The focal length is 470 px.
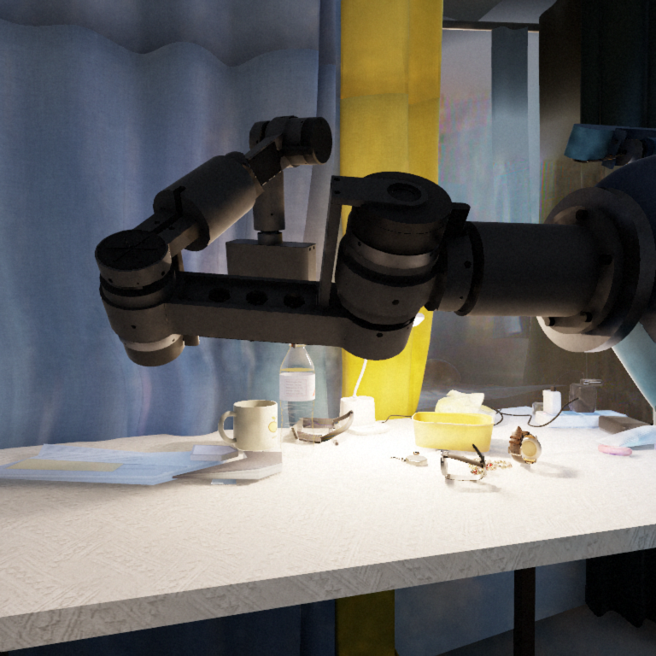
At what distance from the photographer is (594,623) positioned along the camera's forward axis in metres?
1.549

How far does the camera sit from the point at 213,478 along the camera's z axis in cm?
73.2

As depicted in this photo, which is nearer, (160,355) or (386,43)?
(160,355)

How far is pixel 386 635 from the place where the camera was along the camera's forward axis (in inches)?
48.97

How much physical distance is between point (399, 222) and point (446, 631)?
4.856ft

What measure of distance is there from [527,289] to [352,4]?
3.370ft

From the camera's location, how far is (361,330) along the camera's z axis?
0.462 m

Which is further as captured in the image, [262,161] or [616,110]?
[616,110]

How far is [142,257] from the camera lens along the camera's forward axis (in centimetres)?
43.1

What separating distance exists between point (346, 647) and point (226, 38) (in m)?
1.490

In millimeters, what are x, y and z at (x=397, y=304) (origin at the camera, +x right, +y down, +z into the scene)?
(63, -21, 422)

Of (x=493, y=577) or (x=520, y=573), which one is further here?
(x=493, y=577)

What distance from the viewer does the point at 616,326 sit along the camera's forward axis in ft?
1.391

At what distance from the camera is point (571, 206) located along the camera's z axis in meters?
0.487

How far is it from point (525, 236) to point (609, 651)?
160.3 centimetres

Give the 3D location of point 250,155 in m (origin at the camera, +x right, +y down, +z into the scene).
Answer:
(-0.093, -0.208, 0.561)

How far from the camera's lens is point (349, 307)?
1.482ft
